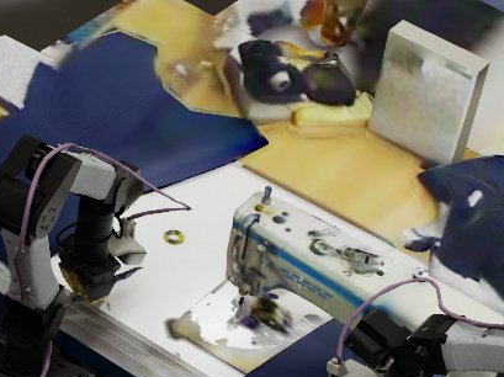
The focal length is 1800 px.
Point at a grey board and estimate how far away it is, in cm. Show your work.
Position in the image: (439, 111)
Opposite edges: (407, 161), (442, 38)
Apparent size = √((442 − 407)² + (161 − 38)²) = 128 px
Real size ≈ 24.6 cm
Distance from the camera = focal length × real size ÷ apparent size = 1800 × 24.6 ÷ 128 = 345.9 cm
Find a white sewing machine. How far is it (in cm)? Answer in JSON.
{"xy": [259, 266], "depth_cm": 278.9}
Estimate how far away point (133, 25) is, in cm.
355.8
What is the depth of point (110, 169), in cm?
267.3
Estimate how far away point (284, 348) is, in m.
2.90
